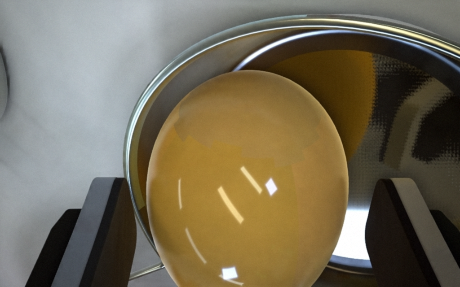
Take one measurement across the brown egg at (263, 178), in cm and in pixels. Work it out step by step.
Actual size ≈ 3.9 cm
Edges: (147, 178), (348, 178)
Size in the image = 348 − 147 = 201 px
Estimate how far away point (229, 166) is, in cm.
7.3
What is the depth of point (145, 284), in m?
0.190
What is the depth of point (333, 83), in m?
0.100
